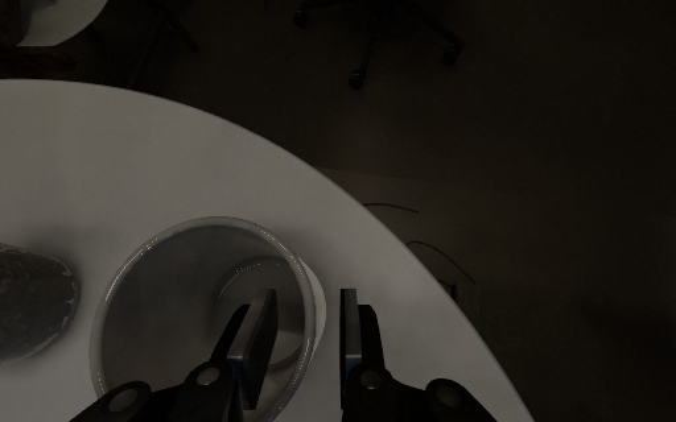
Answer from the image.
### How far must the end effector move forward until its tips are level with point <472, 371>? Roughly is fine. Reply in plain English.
Looks like 4cm.

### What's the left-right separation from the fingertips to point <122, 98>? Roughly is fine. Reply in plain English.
About 18cm left.

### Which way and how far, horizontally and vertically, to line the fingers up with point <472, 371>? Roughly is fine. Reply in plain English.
I'd say 10cm right and 8cm down.

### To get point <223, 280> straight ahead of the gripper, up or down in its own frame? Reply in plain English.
Shift down.

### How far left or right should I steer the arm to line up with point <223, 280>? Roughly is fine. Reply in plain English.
Roughly 7cm left.

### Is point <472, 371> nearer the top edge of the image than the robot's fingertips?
No.

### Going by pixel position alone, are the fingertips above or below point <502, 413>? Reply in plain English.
In the picture, the fingertips are above point <502, 413>.

